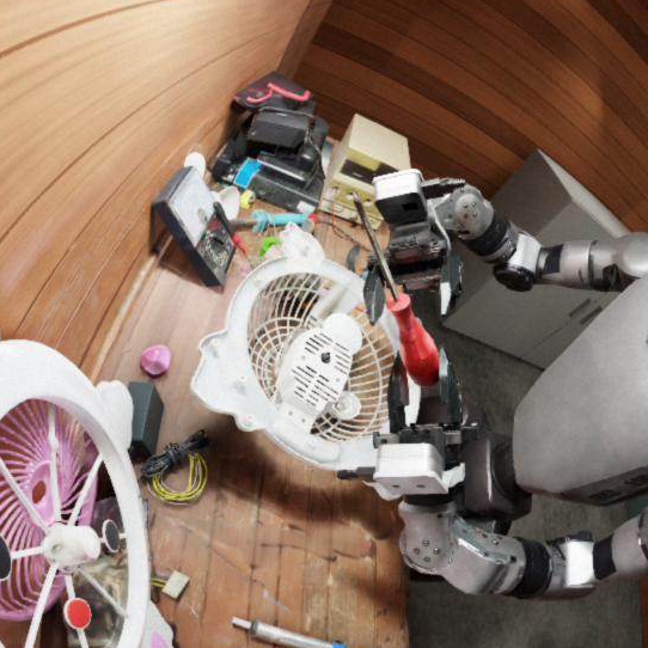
Question: Determine the distance from the black analog multimeter at (191, 197) to the white vented motor cover at (342, 340). (in mm)
Answer: about 275 millimetres

Question: The white fan housing at (221, 366) is how far from the camera in mm?
Answer: about 345 millimetres

Question: Is the white vented motor cover at (342, 340) less than 300 millimetres out from the lens? True or false?
Answer: false

Question: Give an estimate of the distance between the spot at (391, 158) and the red screwdriver at (426, 359). (in mm)
Answer: about 484 millimetres

Question: Along the viewing direction, how far away is the red screwdriver at (426, 359) in mm?
Answer: about 316 millimetres

